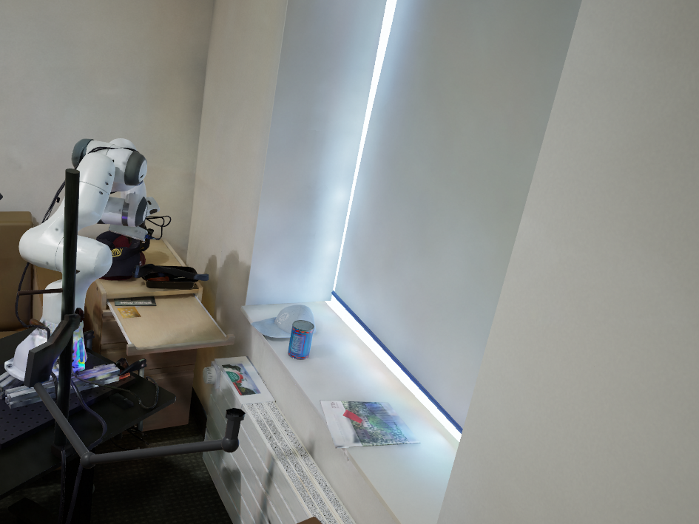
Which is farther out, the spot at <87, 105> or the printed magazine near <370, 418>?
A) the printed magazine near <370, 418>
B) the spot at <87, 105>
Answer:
B) the spot at <87, 105>
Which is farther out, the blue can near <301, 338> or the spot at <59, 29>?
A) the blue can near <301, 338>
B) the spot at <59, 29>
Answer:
B) the spot at <59, 29>
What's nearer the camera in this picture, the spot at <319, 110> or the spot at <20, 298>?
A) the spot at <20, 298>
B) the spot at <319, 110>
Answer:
B) the spot at <319, 110>
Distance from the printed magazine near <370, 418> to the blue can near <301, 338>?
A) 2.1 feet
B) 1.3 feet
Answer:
B) 1.3 feet
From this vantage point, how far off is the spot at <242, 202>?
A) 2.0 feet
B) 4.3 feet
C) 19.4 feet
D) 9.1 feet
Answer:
D) 9.1 feet
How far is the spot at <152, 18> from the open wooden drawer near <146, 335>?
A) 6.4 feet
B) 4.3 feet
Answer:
B) 4.3 feet
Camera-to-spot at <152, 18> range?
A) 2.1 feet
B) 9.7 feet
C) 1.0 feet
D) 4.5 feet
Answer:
B) 9.7 feet
